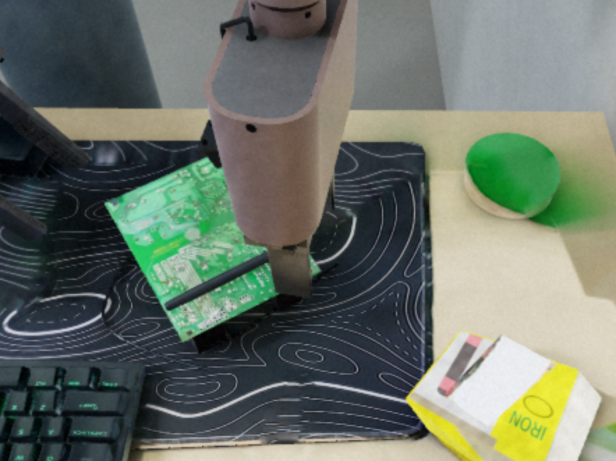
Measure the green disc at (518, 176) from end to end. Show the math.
True size ≈ 8.6 cm
Endpoints: (464, 169), (558, 182)
Size in pixels = sqrt((558 - 464)^2 + (182 - 169)^2) = 95 px
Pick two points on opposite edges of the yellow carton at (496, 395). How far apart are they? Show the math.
True size ≈ 12.5 cm
Endpoints: (440, 355), (579, 454)
Size in pixels = sqrt((579 - 440)^2 + (454 - 355)^2) = 171 px
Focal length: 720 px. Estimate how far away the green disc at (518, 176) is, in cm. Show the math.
Depth = focal length * true size / size in pixels = 720 * 8.6 / 95 = 65.2 cm
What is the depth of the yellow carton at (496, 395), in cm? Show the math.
Depth = focal length * true size / size in pixels = 720 * 12.5 / 171 = 52.6 cm
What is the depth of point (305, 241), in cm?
41.0
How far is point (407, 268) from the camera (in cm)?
60.7
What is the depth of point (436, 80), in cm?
183.8
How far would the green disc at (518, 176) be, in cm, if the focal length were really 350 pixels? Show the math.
Depth = focal length * true size / size in pixels = 350 * 8.6 / 95 = 31.7 cm
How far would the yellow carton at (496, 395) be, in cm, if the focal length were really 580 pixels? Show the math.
Depth = focal length * true size / size in pixels = 580 * 12.5 / 171 = 42.4 cm
